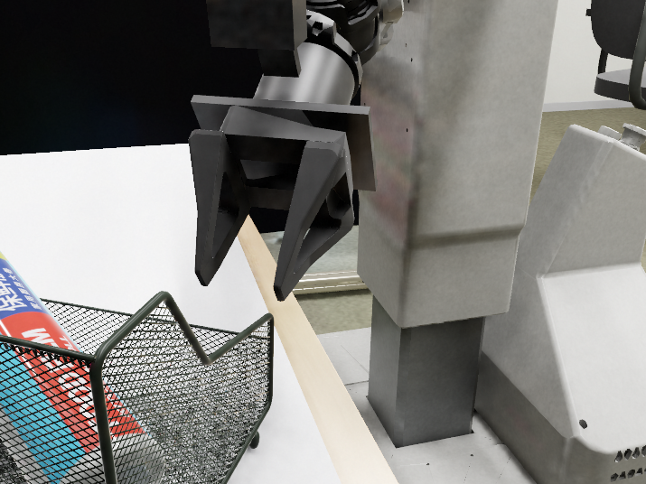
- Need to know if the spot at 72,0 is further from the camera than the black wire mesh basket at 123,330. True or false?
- True
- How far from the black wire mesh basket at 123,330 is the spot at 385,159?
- About 60.6 centimeters
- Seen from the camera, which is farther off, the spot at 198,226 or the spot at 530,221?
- The spot at 530,221
